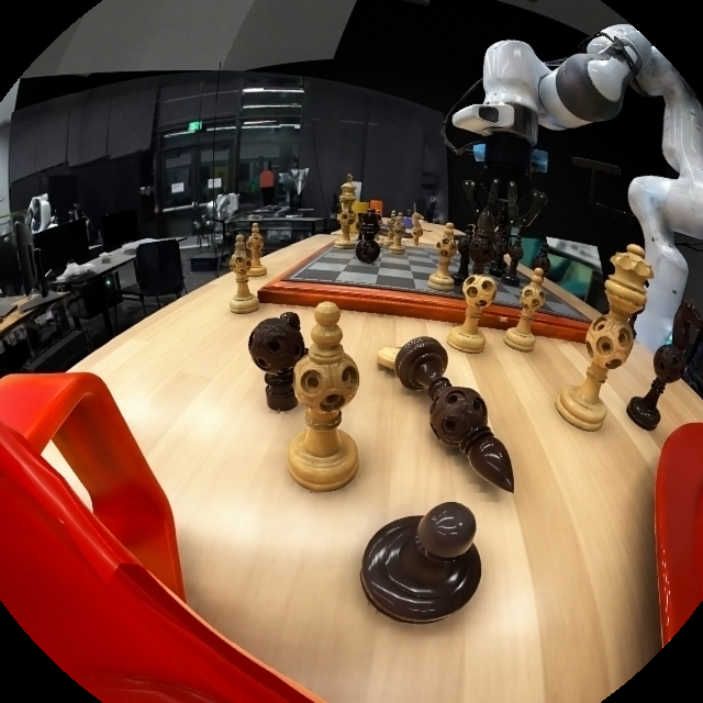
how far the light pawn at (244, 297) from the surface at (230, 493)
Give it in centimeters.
Looks like 19 cm.
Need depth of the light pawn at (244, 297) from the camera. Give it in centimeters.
The light pawn at (244, 297) sits about 25 cm away.
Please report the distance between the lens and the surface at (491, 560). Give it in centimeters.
Looks like 8 cm.
